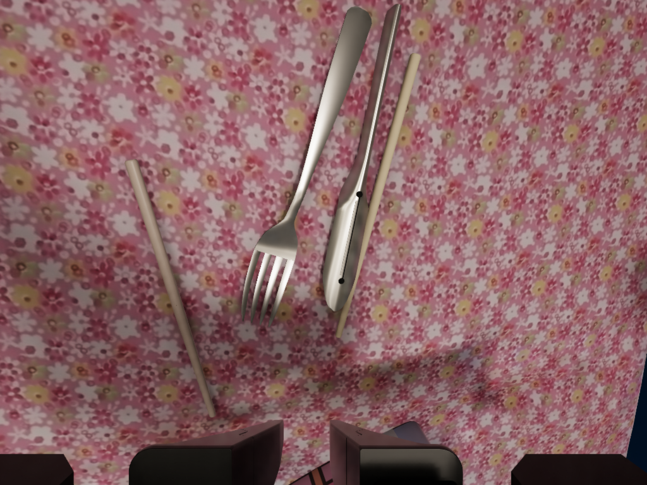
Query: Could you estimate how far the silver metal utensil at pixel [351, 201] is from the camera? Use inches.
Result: It's roughly 9.5 inches from the lens.
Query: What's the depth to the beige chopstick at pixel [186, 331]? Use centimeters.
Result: Roughly 23.8 centimeters.
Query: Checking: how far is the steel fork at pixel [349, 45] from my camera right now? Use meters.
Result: Close to 0.222 meters.
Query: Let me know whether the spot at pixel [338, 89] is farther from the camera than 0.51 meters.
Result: No.
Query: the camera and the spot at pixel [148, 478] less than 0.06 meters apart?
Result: No.
